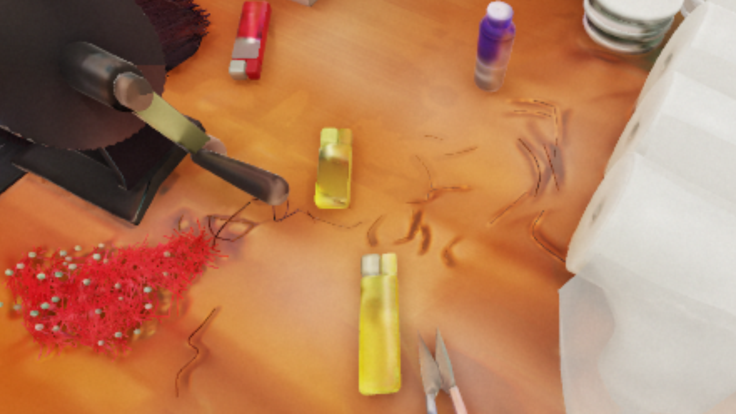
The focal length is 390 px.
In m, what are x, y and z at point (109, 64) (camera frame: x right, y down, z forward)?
(-0.097, -0.053, 0.188)

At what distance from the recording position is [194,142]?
0.23m

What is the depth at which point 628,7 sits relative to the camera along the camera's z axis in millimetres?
270

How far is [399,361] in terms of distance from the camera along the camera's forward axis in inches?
7.58

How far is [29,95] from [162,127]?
0.144 ft

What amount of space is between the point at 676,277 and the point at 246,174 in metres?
0.21

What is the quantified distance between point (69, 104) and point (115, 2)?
4.8 cm

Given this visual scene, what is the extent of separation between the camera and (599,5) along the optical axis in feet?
0.91

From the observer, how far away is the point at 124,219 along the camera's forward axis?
0.885 feet

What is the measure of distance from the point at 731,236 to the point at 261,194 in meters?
0.22

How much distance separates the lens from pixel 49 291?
0.25 meters

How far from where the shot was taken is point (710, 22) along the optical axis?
7.60 inches

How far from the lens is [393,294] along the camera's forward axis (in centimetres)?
21.0

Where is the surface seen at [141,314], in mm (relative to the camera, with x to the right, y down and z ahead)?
(-117, 63, 232)
